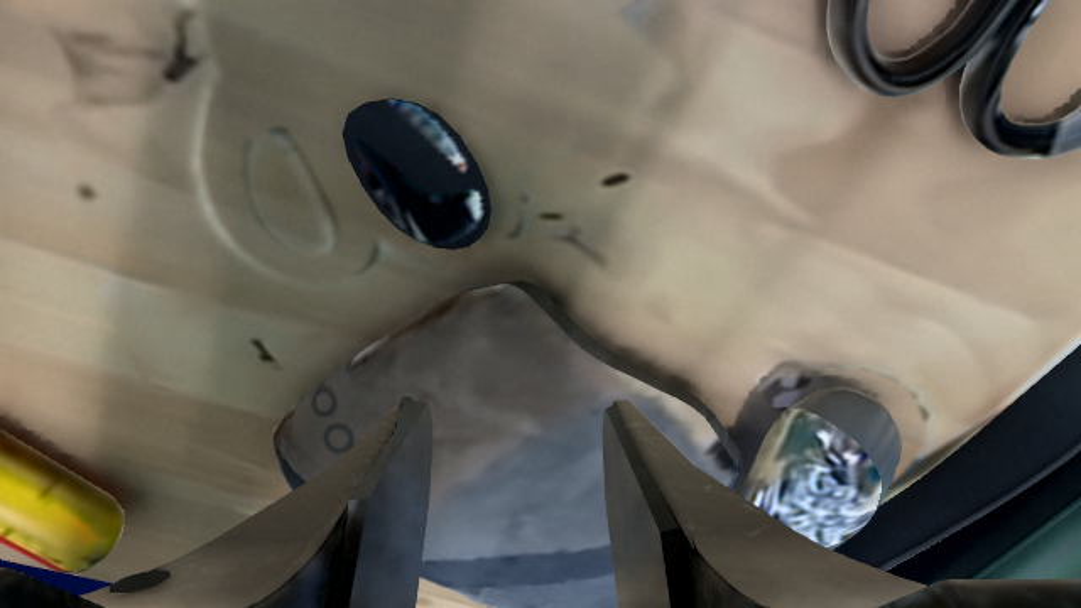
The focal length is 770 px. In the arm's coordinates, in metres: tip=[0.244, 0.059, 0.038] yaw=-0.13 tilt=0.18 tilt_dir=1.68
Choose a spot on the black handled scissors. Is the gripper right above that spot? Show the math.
Black handled scissors: at (992, 27)
Where the gripper would land: (525, 213)
Offset right in the image ≈ 0.092 m
Offset up in the image ≈ 0.051 m
Image right, in the arm's axes = (cos(yaw), sin(yaw)) = (cos(-0.13), sin(-0.13)) = (0.992, -0.130)
Image up, in the arm's axes = (-sin(yaw), cos(yaw)) = (0.130, 0.992)
Move = offset right * image right + offset up * image up = 0.092 * (0.992, -0.130) + 0.051 * (0.130, 0.992) = (0.098, 0.039) m
Goal = tip + move = (0.244, 0.059) + (0.098, 0.039) = (0.342, 0.098) m
Distance to move = sqrt(0.098^2 + 0.039^2) = 0.105 m
Lined up (within 0.02 m)? 0.105 >= 0.02, so no
